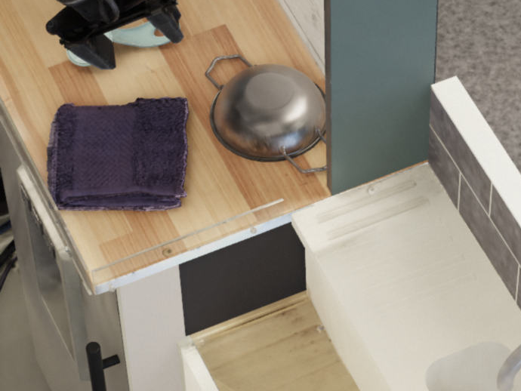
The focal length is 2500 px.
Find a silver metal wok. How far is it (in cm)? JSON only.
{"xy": [271, 125], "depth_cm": 199.0}
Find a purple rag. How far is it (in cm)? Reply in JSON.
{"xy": [140, 137], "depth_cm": 200.0}
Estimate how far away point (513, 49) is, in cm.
286.5
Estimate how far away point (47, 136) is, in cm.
201.3
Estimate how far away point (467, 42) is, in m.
2.871
